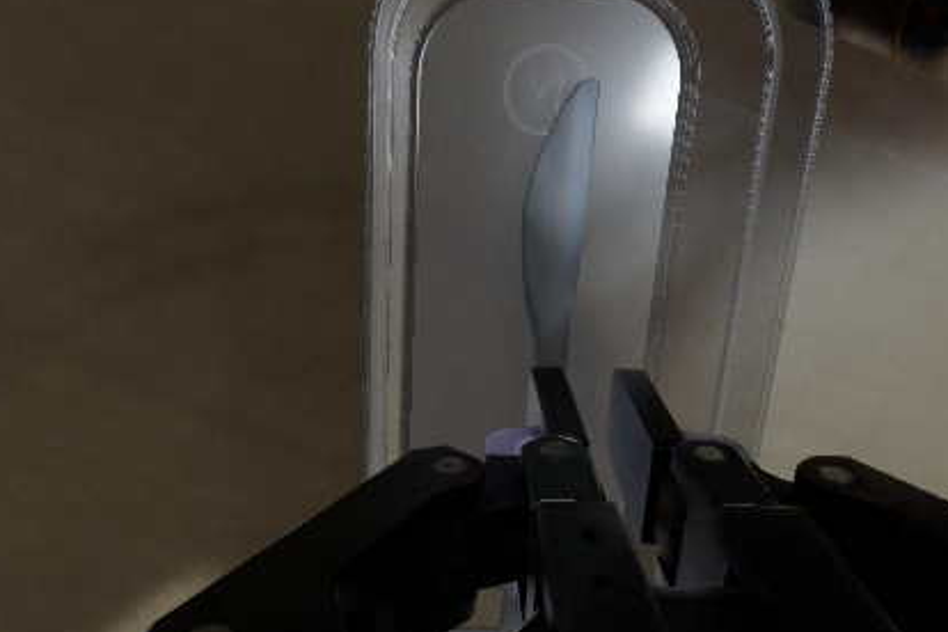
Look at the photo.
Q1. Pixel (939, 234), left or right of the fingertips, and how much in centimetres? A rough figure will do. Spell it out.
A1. Right: ten centimetres.

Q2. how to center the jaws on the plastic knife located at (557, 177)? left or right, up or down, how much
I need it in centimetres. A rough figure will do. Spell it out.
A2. Left: zero centimetres, up: five centimetres.

